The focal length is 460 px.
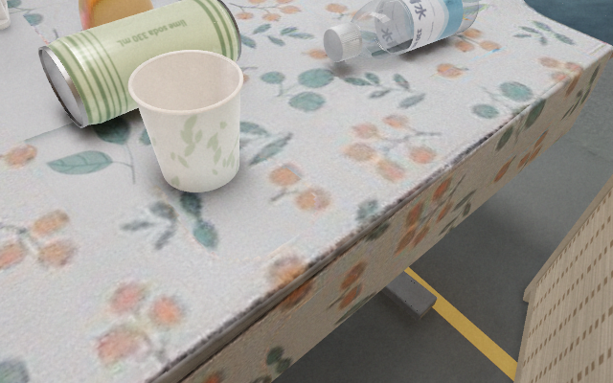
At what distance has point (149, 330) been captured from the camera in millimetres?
247

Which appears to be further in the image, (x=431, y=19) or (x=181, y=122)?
(x=431, y=19)

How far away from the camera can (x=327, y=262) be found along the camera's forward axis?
0.287m

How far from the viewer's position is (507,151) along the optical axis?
0.422m

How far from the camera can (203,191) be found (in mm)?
319

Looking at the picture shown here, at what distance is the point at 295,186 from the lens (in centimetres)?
32.7

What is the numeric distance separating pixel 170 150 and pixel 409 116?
20.1 cm

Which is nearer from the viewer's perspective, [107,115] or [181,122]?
[181,122]

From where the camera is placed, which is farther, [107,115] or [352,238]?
[107,115]

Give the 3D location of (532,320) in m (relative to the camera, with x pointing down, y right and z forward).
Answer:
(0.274, 0.479, 0.985)

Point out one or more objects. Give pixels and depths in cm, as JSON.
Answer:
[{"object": "paper cup", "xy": [210, 85], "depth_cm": 32.5}]

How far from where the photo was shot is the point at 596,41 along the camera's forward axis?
492 mm

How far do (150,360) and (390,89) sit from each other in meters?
0.296

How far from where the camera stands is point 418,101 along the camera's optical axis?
40.4cm

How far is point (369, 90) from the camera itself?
1.356 ft

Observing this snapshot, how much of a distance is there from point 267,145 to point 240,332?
5.93 inches

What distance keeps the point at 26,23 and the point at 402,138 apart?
400 millimetres

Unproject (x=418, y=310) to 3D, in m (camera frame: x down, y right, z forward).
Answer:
(0.270, 0.253, 1.051)
